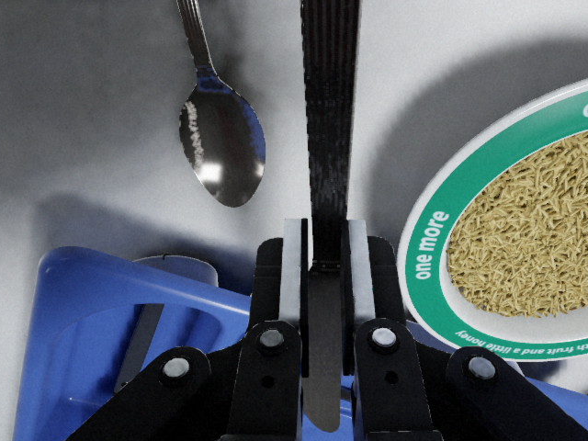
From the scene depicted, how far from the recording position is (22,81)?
0.212m

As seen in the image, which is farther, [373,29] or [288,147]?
[288,147]

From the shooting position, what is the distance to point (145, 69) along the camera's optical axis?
0.207 meters

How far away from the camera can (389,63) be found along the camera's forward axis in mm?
203

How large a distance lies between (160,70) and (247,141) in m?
0.048

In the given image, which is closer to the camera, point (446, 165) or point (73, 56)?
point (446, 165)

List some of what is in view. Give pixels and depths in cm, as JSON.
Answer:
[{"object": "ribbed spoon", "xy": [228, 163], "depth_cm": 23.4}]

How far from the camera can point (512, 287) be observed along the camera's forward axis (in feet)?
0.776

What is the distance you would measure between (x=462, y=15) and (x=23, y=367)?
0.281 meters

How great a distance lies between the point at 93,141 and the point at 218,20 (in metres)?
0.085

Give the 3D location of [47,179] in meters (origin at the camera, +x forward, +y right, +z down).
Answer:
(0.244, -0.123, -0.020)

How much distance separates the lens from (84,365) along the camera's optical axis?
0.340 m

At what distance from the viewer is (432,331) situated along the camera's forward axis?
0.242m

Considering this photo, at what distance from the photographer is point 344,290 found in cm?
11.0

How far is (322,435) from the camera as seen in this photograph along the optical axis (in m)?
0.399

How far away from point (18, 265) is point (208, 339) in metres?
0.119

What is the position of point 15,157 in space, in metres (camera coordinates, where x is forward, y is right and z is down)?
(0.237, -0.134, -0.030)

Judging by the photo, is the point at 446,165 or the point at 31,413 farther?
the point at 31,413
